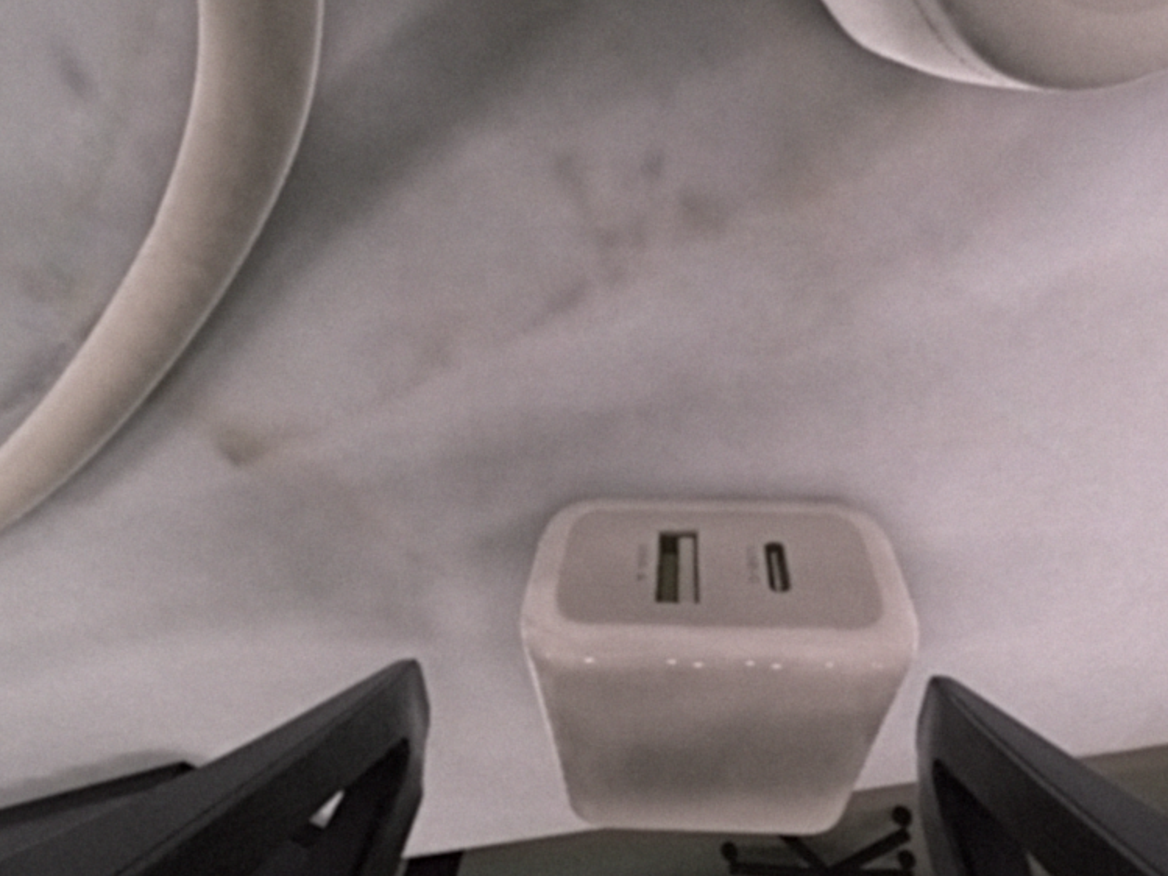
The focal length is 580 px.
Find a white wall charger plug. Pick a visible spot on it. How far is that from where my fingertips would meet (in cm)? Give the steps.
Where the fingertips would meet: at (666, 706), depth ≈ 9.5 cm
White wall charger plug: at (697, 621), depth ≈ 6.6 cm
Ahead = object depth - fingertip depth = 6.6 - 9.5 = -2.9 cm
Right of the fingertips ≈ 0.4 cm
Down from the fingertips ≈ -2.0 cm
Distance = √(ahead² + right² + down²) = √((-2.9)² + 0.4² + (-2.0)²) = 3.5 cm
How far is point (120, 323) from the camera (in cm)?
6.2
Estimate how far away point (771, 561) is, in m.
0.076
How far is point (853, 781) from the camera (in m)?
0.083
